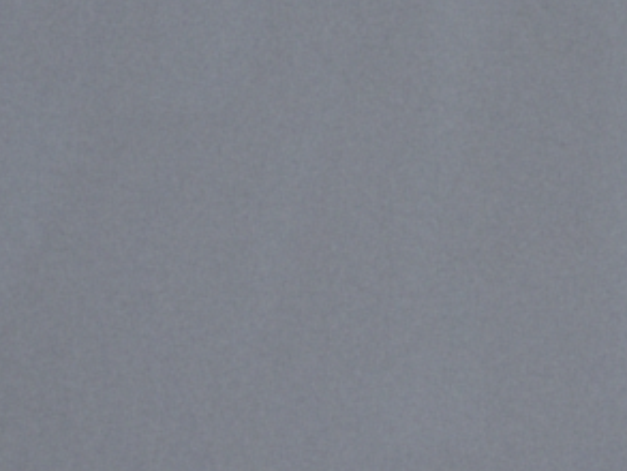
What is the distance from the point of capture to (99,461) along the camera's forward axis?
6.4 centimetres

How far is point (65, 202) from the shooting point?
0.066 meters

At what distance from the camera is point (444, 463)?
0.062 metres

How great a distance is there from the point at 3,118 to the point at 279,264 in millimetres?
17

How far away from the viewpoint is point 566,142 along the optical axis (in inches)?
2.51

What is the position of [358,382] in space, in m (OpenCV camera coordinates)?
(0.002, 0.008, 0.063)

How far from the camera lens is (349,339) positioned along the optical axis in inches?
2.51

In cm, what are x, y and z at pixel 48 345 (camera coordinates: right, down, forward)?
(-1.4, 0.6, 6.5)

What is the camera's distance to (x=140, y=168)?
0.066 meters

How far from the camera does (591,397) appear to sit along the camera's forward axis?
6.2cm

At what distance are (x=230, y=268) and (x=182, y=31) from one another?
0.043 feet

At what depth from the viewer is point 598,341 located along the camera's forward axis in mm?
62

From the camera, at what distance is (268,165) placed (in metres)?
0.065

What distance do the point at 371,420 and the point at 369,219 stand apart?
11 mm

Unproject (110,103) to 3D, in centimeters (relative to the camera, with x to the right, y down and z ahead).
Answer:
(-1.1, -0.7, 6.7)

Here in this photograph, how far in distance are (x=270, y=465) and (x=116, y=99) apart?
2.1 cm

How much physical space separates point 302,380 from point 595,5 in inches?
1.00
